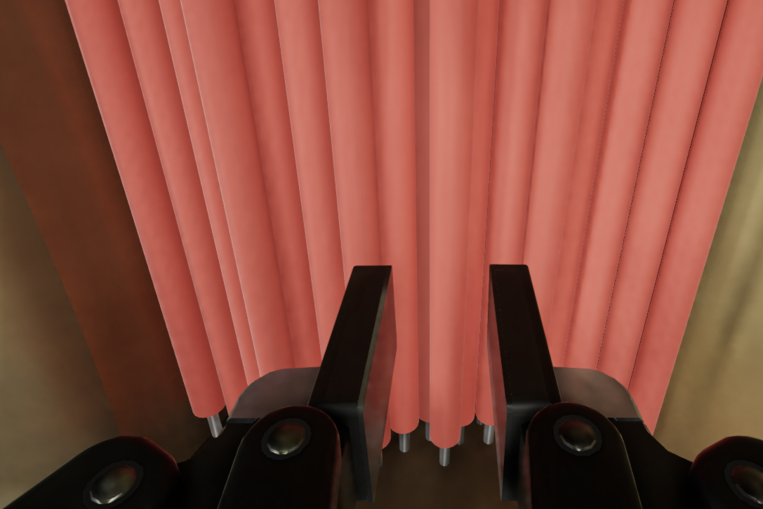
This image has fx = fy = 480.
lateral delta fingertips to pixel (66, 17)
12.9cm to the left
Measure how far the red tube at (452, 239) is from the gripper's fingertips.
about 6.7cm
Find how much pixel (66, 17) is above or below the end effector axis, per the wrist camera.
5.0cm up
How far forward, along the gripper's axis, is pixel (66, 17) from the tips of the jaws?
about 9.1cm
